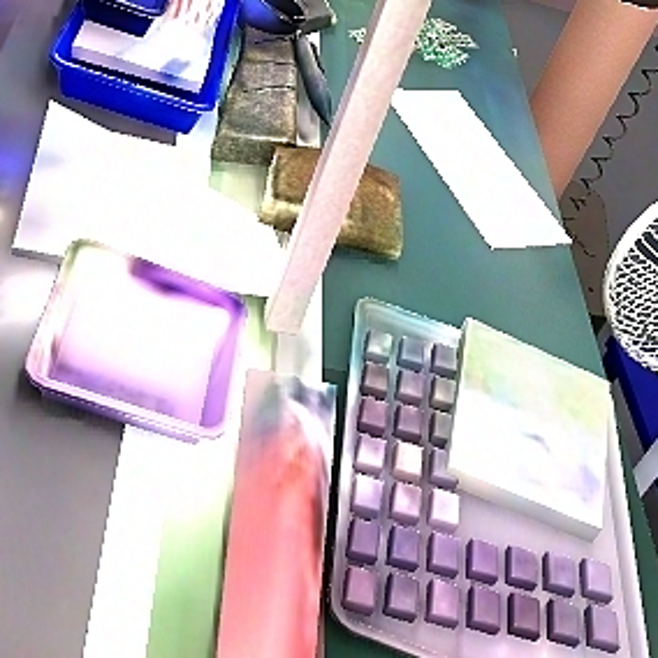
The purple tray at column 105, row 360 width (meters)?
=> 0.211
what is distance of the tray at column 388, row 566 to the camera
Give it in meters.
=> 1.043
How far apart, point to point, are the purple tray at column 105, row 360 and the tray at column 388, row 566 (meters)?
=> 0.362
